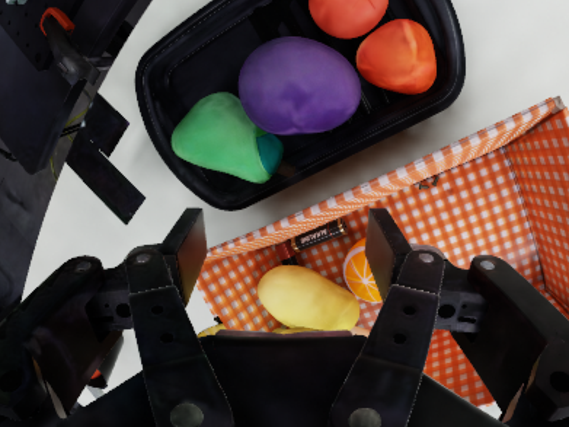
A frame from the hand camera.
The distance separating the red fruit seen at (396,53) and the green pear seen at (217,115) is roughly 12.5 cm.
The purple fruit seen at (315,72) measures 8.0 cm across.
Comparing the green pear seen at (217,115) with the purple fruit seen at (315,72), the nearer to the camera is the purple fruit.
